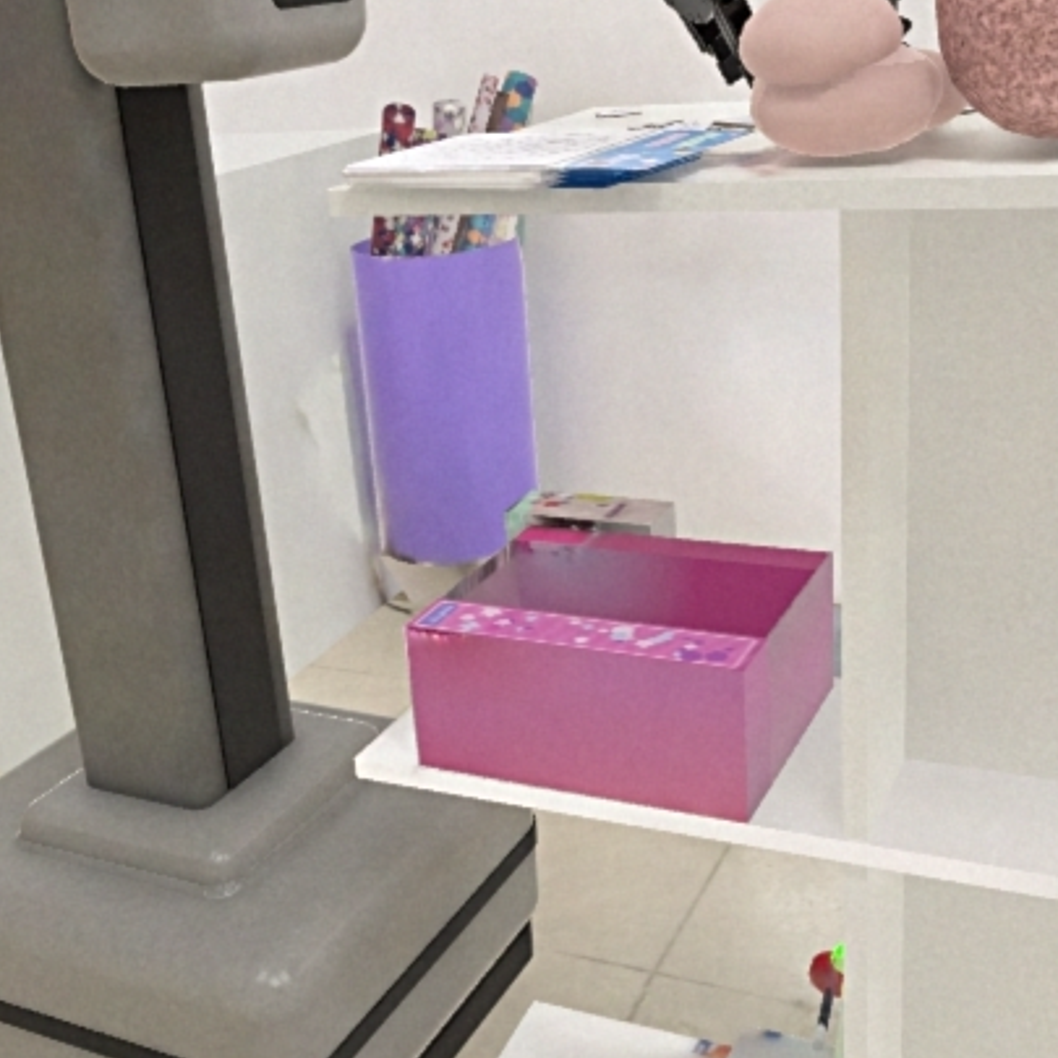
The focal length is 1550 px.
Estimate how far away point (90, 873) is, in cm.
149.7
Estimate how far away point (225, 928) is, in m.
1.392
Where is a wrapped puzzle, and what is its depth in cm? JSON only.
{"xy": [609, 152], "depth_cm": 85.3}
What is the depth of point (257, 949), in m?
1.358
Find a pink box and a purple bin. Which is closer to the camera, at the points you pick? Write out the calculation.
Pink box: at (651, 706), depth ≈ 103.3 cm
Purple bin: at (434, 408), depth ≈ 258.4 cm
Comparison: 103.3 < 258.4
Closer: pink box
